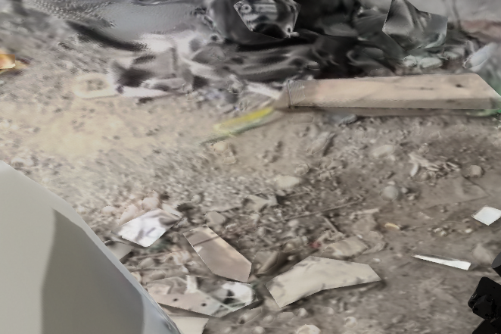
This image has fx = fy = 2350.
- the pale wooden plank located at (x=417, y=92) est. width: 0.07 m.
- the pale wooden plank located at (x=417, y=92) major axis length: 0.44 m.
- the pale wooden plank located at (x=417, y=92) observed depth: 4.90 m.
